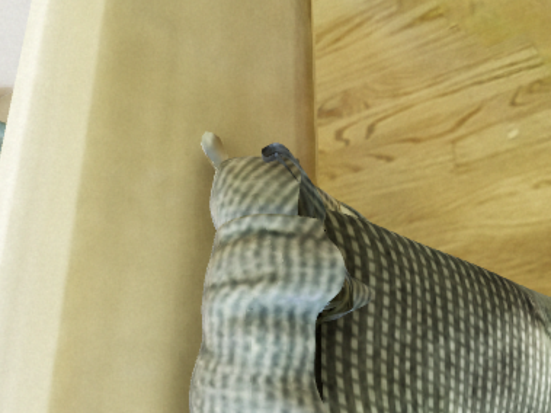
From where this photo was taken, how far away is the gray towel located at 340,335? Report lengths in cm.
23.5 centimeters.
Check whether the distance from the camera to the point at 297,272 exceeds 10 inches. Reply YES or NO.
NO.
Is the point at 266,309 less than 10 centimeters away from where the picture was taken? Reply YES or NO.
NO.
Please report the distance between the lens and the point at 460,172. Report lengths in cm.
111.6 centimeters.
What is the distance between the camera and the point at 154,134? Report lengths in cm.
24.1 centimeters.
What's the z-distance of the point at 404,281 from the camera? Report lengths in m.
0.263 meters.
